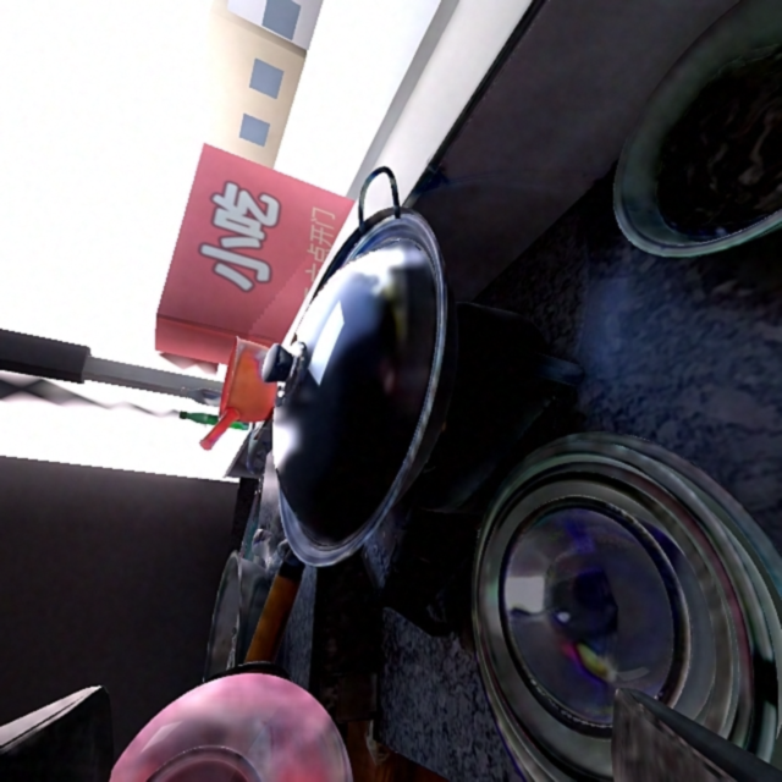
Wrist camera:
**Question:** Which way is the round bowl at (578, 562) from the fingertips, left or right, and how far (m)? Just the number. Count right as positive.
**Answer:** 0.154

**Question:** Which way is the dark domed wok lid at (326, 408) from the fingertips, left or right, and how far (m)? Just the number. Positive means right.
**Answer:** -0.049

**Question:** Which way is the spot at (258, 694) from the fingertips, left or right, and how far (m)? Just the number. Positive means right.
**Answer:** -0.058

**Question:** Which way is the spot at (770, 588) from the fingertips, left or right, and how far (m)? Just the number. Use signs: + is right.
**Answer:** 0.237

**Question:** Which way is the spot at (324, 743) from the fingertips, left or right, and how far (m)? Just the number. Use signs: + is right.
**Answer:** -0.026

**Question:** Would a 0.12 m advance of the TCP along its approach vector fall short of the round bowl at (578, 562)? Answer yes or no.
**Answer:** yes

**Question:** How far should I advance the hand so its fingertips are level with the dark domed wok lid (m)? Just the number.
**Answer:** 0.324

**Question:** How far must the jaws travel forward to reach the level of the spot at (324, 743) (m)? Just the number.
**Answer:** 0.137

